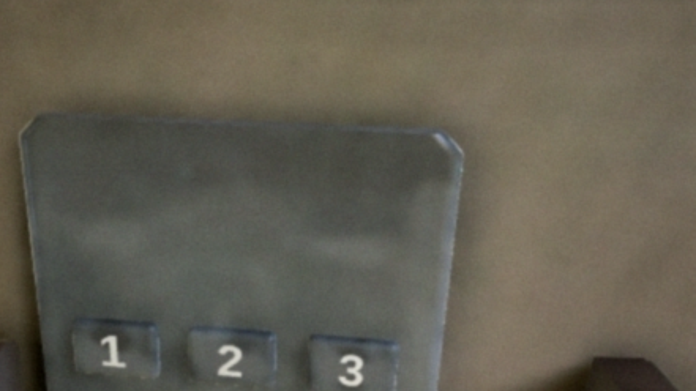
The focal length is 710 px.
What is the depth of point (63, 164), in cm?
7.0
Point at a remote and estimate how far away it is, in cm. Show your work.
Location: (243, 248)
Opposite edges: (38, 305), (446, 305)
Apparent size = 446 − 38 = 408 px
Actual size ≈ 4.3 cm
Depth = focal length × actual size / apparent size = 710 × 4.3 / 408 = 7.5 cm
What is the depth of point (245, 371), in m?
0.074
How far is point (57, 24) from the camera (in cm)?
6.7
